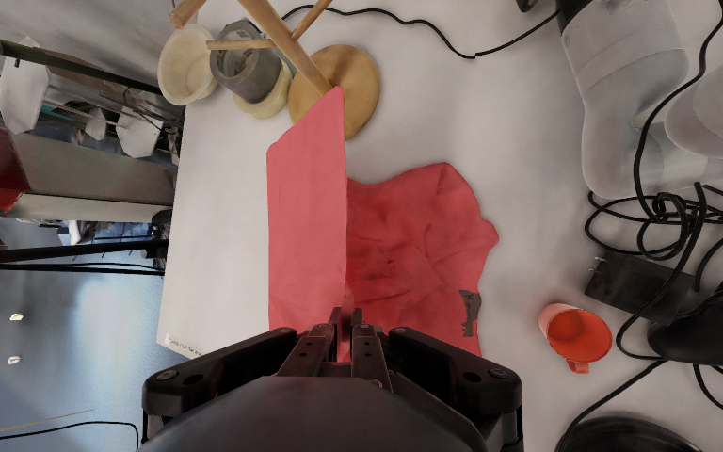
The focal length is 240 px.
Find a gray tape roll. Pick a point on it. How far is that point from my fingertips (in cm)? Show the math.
Where the fingertips would meet: pixel (348, 323), depth ≈ 16.9 cm
Gray tape roll: pixel (255, 79), depth ≈ 37.7 cm
Forward = object depth − fingertip depth = 37.7 − 16.9 = 20.8 cm
Right of the fingertips ≈ -16.0 cm
Down from the fingertips ≈ -30.3 cm
Straight-line distance = √(forward² + right² + down²) = √(20.8² + (-16.0)² + (-30.3)²) = 40.1 cm
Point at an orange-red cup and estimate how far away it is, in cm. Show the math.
Location: (578, 339)
Edges: (555, 351), (593, 313)
Apparent size = √((593 − 555)² + (351 − 313)²) = 54 px
Actual size ≈ 5.8 cm
Distance = focal length × actual size / apparent size = 240 × 5.8 / 54 = 25.8 cm
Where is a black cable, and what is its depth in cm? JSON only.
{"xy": [686, 253], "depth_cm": 20.7}
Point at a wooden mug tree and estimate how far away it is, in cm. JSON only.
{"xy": [347, 73], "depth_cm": 37.7}
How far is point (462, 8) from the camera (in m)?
0.34
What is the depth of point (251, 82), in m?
0.38
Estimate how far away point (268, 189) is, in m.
0.26
